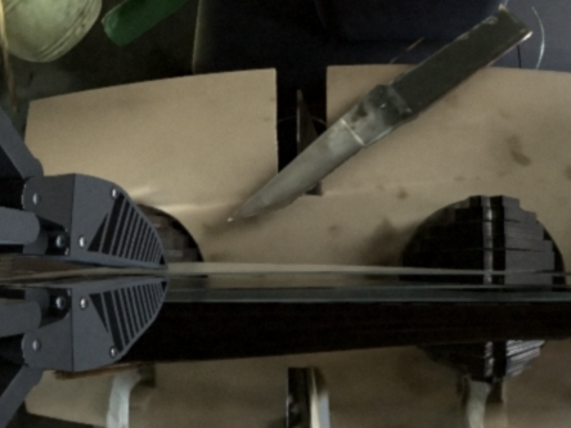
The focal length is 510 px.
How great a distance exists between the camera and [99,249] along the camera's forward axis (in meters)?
0.14

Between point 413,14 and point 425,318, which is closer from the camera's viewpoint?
point 425,318

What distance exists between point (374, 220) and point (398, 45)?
0.894 feet

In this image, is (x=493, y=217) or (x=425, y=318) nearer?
(x=425, y=318)

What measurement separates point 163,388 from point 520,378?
20.7 cm

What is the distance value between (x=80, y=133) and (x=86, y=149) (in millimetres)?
13

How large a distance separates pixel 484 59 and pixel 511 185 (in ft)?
0.23

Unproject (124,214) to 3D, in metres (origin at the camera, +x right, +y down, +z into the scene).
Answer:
(-0.052, -0.001, 0.156)

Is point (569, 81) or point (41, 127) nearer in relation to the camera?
point (569, 81)

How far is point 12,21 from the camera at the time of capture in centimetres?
70.2

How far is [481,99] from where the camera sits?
0.845 feet

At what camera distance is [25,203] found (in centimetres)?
10.9

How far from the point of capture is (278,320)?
0.19 m

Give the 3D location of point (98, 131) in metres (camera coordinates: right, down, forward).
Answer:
(-0.120, -0.054, 0.308)

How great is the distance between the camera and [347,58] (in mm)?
480

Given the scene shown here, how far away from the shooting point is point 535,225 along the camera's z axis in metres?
0.23

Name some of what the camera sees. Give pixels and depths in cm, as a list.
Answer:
- dark handled knife (471, 59): 25.4 cm
- cream container (17, 9): 68.8 cm

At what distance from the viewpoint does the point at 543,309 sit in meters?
0.17
